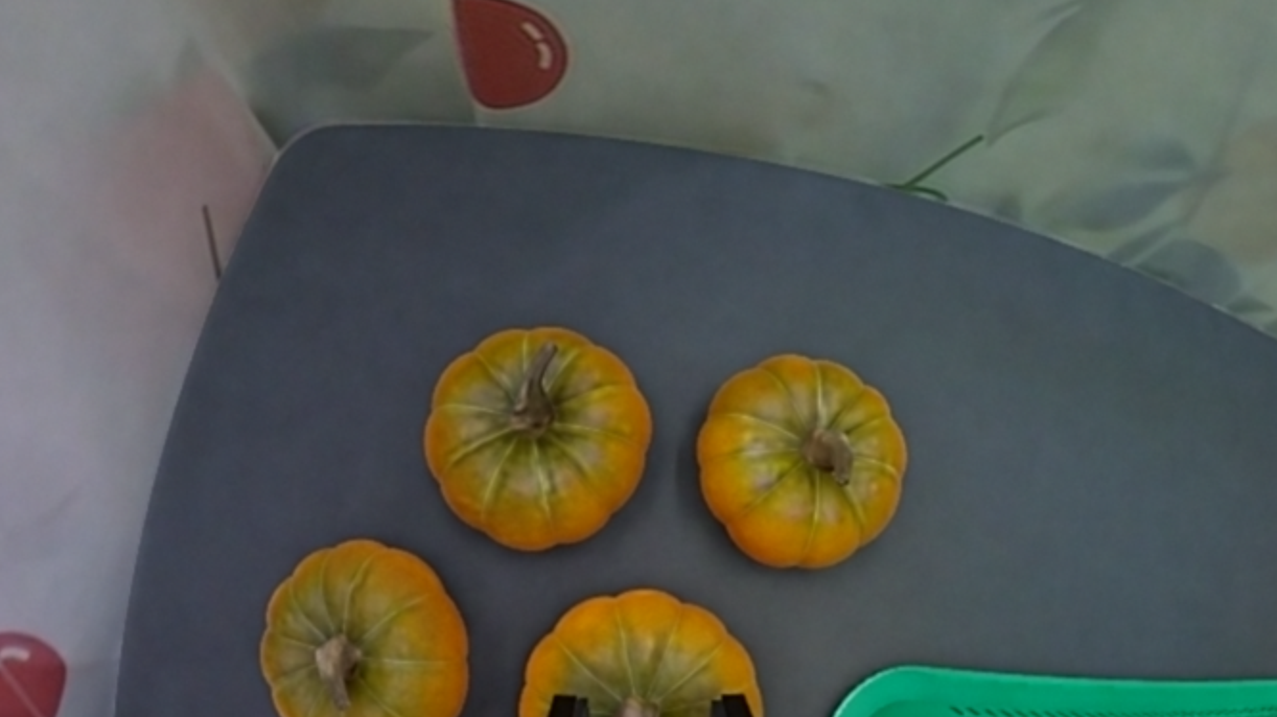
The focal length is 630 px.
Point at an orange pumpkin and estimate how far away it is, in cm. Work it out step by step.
Location: (514, 430)
Edges: (439, 379), (632, 492)
Size in the image = √((632 - 439)² + (492 - 379)²) = 224 px
Real size ≈ 7.8 cm
Distance from the camera = focal length · real size / size in the image = 630 · 7.8 / 224 = 21.9 cm
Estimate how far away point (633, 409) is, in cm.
21.1
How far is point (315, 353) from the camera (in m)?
0.264
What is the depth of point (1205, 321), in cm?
27.5
